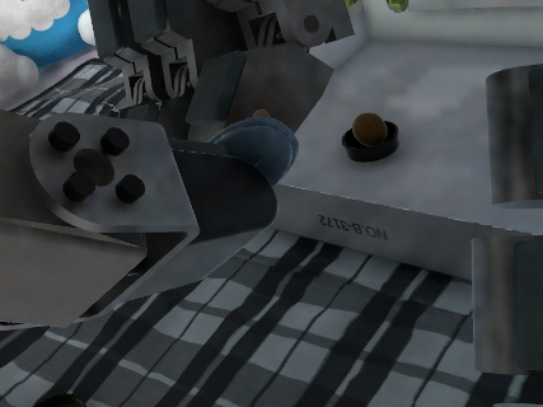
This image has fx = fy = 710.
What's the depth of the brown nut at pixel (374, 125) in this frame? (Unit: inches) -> about 15.8 inches
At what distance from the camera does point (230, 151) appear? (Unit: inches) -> about 5.4 inches
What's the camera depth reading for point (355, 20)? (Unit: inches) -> about 21.1 inches
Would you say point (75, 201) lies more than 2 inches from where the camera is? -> yes
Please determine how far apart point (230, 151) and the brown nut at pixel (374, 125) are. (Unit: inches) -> about 10.7 inches
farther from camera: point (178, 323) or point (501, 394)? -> point (178, 323)
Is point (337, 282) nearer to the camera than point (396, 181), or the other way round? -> point (337, 282)
